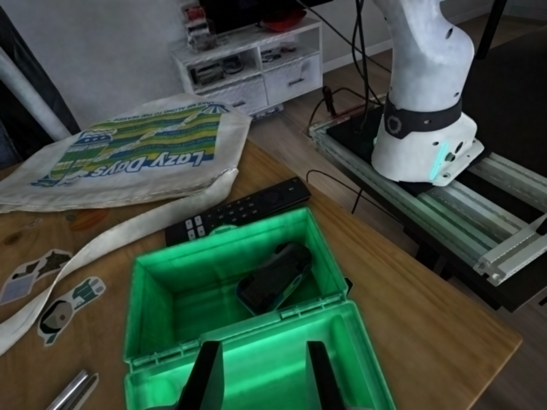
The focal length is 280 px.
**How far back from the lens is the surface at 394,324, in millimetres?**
About 211 mm.

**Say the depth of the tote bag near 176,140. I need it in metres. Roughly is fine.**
About 0.44 m.

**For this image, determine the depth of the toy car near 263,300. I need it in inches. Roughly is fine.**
About 8 in.

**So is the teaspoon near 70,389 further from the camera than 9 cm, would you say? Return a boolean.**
True

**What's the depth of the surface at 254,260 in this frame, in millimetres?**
About 247 mm.

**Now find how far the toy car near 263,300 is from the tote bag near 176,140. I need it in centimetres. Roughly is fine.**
About 32 cm.

